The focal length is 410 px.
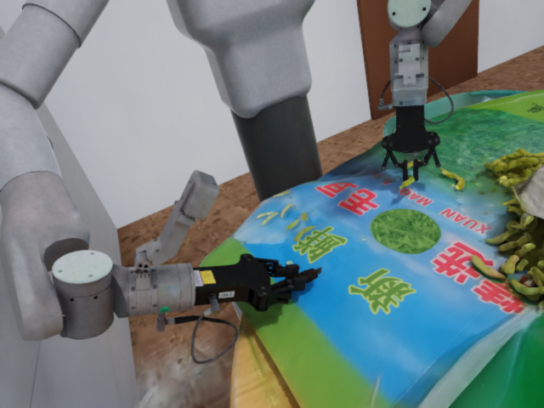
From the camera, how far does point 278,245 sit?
672 millimetres

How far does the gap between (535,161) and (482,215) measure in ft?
0.378

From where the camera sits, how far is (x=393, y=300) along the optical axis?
506 mm

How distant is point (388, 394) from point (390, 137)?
40.3 centimetres

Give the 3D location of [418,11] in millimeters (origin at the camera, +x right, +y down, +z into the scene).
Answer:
(209, -274, 578)

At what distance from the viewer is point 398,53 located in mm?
609

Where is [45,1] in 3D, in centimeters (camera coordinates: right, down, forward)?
(-32.6, -29.2, 58.4)

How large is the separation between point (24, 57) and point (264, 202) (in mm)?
450

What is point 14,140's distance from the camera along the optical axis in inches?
19.76

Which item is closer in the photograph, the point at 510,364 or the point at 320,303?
the point at 510,364

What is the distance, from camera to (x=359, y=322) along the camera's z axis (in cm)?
49.6

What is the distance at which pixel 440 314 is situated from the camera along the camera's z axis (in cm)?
48.1

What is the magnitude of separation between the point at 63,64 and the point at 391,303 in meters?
0.583

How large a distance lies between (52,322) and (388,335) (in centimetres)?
36.4

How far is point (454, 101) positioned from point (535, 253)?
0.861 meters

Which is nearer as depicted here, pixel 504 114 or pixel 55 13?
pixel 55 13

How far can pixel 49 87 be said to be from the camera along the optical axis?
0.604 m

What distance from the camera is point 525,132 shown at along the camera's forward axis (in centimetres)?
76.8

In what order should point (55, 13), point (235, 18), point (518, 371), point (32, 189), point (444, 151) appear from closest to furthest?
point (518, 371)
point (32, 189)
point (55, 13)
point (235, 18)
point (444, 151)

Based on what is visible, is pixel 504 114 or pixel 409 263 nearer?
pixel 409 263

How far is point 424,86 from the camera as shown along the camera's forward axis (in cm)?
51.0

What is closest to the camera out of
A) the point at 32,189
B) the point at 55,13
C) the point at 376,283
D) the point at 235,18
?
the point at 32,189

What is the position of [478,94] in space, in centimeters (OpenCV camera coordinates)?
(63.3, -33.6, 124.6)
